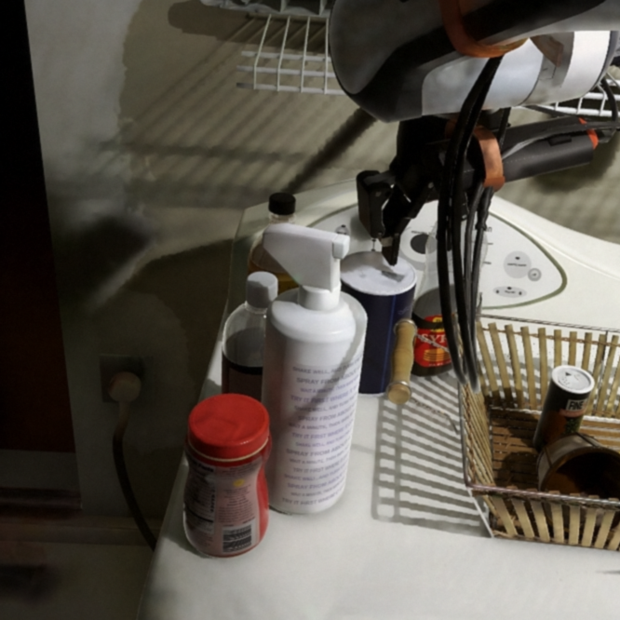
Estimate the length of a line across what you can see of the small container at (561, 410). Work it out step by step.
Physical size: about 4.0 cm
Edge pixels: (542, 405), (583, 417)
Apparent size = sqrt((583 - 542)^2 + (417 - 405)^2) = 43 px
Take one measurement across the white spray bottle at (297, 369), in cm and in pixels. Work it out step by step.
Physical size: about 8.2 cm
Edge pixels: (262, 369), (361, 369)
Apparent size = 361 - 262 = 99 px
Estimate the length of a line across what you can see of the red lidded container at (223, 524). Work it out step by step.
Physical size: about 6.9 cm
Edge pixels: (184, 493), (268, 494)
Apparent size = sqrt((268 - 184)^2 + (494 - 493)^2) = 84 px
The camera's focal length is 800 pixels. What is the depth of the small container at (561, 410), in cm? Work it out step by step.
Distance from the camera = focal length * physical size / apparent size = 800 * 4.0 / 43 = 74.4 cm
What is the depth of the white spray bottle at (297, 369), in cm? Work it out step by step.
Distance from the camera = focal length * physical size / apparent size = 800 * 8.2 / 99 = 66.3 cm
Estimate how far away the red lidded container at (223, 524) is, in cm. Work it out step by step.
Distance from the camera = focal length * physical size / apparent size = 800 * 6.9 / 84 = 65.7 cm
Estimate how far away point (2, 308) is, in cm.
219.6
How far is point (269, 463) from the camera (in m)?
0.705
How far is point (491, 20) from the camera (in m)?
0.363
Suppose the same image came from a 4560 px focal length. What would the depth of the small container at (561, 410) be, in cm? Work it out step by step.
Distance from the camera = focal length * physical size / apparent size = 4560 * 4.0 / 43 = 424.2 cm
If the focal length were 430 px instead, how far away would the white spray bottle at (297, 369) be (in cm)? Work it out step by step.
Distance from the camera = focal length * physical size / apparent size = 430 * 8.2 / 99 = 35.6 cm
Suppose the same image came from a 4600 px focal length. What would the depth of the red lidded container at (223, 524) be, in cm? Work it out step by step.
Distance from the camera = focal length * physical size / apparent size = 4600 * 6.9 / 84 = 377.9 cm
